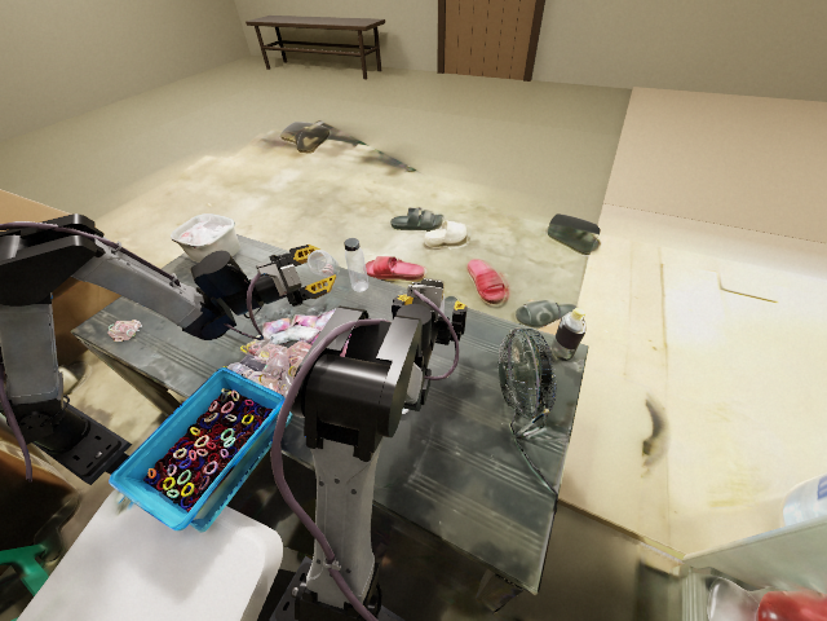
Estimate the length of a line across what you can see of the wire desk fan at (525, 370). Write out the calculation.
Actual size ≈ 19.8 cm
Opposite edges: (520, 327), (534, 432)
Size in pixels = sqrt((534 - 520)^2 + (432 - 327)^2) = 106 px
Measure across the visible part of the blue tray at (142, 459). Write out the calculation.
Actual size ≈ 17.7 cm
Opposite edges: (167, 417), (246, 478)
Size in pixels = sqrt((246 - 167)^2 + (478 - 417)^2) = 100 px
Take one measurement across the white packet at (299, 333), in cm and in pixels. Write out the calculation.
Actual size ≈ 11.1 cm
Opposite edges: (270, 337), (317, 332)
Size in pixels = sqrt((317 - 270)^2 + (337 - 332)^2) = 47 px
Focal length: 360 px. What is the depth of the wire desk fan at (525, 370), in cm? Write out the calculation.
Depth = focal length * actual size / size in pixels = 360 * 19.8 / 106 = 67.2 cm
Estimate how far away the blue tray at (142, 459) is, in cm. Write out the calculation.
Depth = focal length * actual size / size in pixels = 360 * 17.7 / 100 = 63.7 cm
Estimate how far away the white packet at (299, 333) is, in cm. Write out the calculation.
Depth = focal length * actual size / size in pixels = 360 * 11.1 / 47 = 85.0 cm
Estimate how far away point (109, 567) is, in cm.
55.5
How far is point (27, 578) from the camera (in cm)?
82.8
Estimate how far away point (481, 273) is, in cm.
149.2
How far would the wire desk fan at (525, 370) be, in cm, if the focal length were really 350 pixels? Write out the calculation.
Depth = focal length * actual size / size in pixels = 350 * 19.8 / 106 = 65.4 cm
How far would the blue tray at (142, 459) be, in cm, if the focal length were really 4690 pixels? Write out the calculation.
Depth = focal length * actual size / size in pixels = 4690 * 17.7 / 100 = 830.1 cm
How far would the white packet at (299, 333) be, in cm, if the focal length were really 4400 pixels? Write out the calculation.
Depth = focal length * actual size / size in pixels = 4400 * 11.1 / 47 = 1039.1 cm
